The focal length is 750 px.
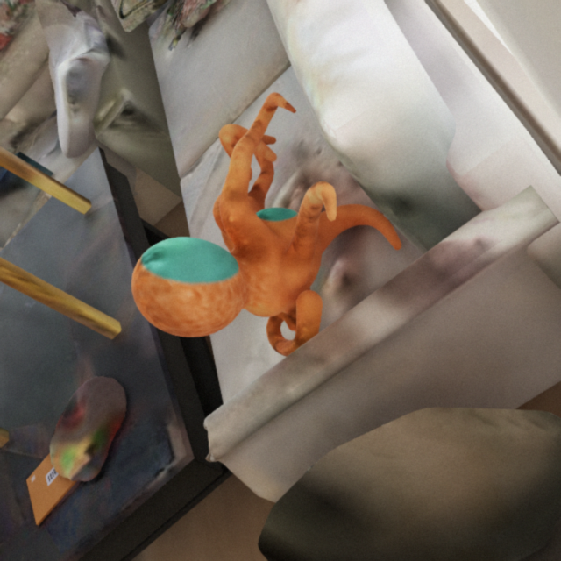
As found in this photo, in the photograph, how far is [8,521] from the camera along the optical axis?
1.686 metres

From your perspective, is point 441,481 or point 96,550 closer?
point 441,481

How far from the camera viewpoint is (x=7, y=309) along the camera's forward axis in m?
2.184

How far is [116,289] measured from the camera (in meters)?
1.843

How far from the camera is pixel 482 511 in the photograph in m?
1.104

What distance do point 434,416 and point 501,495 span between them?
0.182 m

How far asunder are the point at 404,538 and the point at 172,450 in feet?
1.687

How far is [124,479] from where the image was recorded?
1490 mm

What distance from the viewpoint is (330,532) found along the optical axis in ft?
3.615

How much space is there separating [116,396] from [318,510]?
0.674 metres

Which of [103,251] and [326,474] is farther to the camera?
[103,251]

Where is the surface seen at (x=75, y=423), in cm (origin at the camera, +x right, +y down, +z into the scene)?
(-45.6, 31.9, 167.2)

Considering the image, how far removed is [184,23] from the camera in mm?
2219

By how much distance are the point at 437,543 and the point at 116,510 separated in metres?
0.652

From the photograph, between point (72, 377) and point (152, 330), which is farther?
point (72, 377)

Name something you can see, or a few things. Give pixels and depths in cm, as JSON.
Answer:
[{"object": "flat orange-brown rectangle", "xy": [50, 491], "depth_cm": 162.4}]

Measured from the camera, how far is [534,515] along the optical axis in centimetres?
115.6

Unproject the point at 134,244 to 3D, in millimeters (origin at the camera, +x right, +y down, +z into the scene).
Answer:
(-390, -95, 2009)
